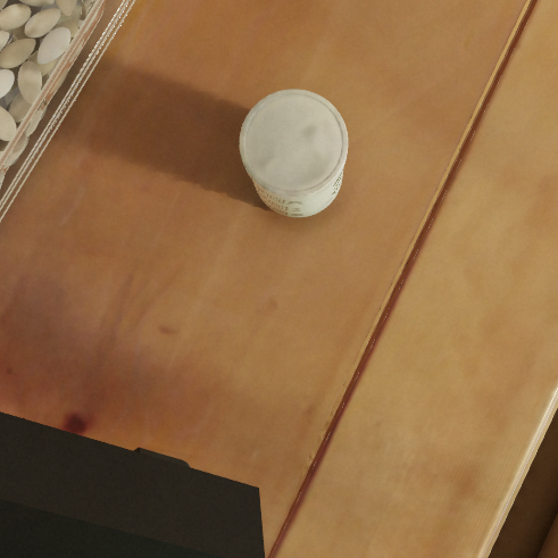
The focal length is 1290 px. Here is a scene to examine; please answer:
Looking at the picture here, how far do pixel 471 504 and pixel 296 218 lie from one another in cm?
14.8

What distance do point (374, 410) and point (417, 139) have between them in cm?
12.3

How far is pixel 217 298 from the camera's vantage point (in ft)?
1.910

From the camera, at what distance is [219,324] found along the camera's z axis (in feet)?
1.908

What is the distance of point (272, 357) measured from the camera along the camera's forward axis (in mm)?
580

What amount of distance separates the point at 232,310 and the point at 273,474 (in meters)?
0.075

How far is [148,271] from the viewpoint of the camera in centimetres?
58.4

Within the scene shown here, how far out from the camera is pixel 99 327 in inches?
22.97

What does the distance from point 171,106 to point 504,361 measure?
189 millimetres

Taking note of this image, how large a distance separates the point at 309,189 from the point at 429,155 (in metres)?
0.110

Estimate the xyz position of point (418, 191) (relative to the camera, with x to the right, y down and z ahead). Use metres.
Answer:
(0.063, -0.039, 0.581)

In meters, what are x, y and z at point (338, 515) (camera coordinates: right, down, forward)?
(0.026, 0.104, 0.576)

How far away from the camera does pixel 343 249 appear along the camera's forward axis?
0.581 m

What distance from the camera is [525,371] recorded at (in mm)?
576

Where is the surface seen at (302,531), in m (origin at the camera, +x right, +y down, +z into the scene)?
(0.010, 0.111, 0.576)

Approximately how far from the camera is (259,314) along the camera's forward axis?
581 millimetres

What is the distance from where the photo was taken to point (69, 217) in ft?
1.924
